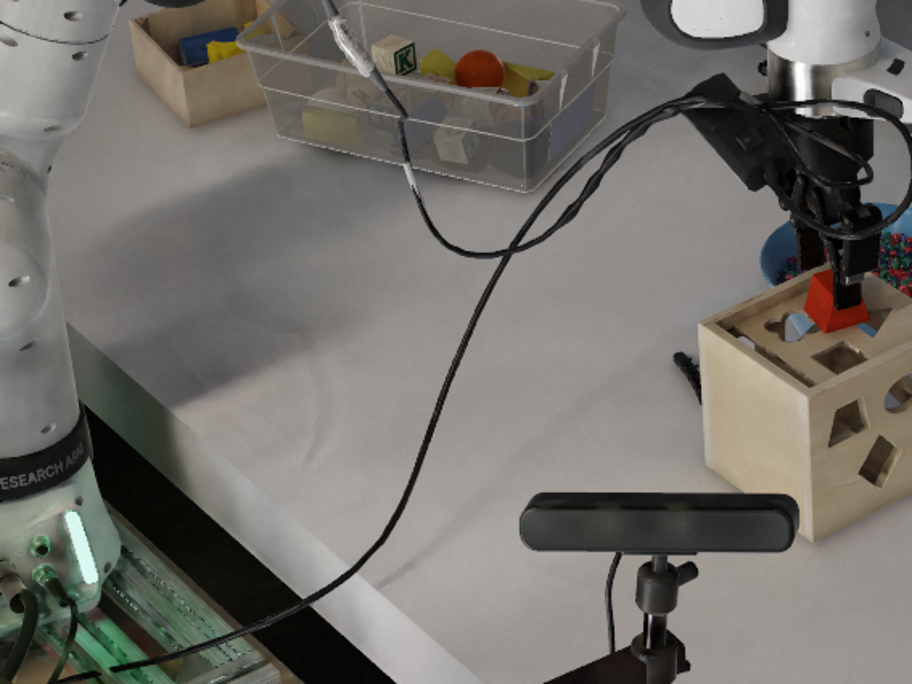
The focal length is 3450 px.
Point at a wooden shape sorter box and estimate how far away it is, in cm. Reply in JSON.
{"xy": [764, 407], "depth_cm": 271.2}
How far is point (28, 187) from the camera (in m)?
2.70
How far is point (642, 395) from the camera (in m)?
2.92
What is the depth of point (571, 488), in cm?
281.2
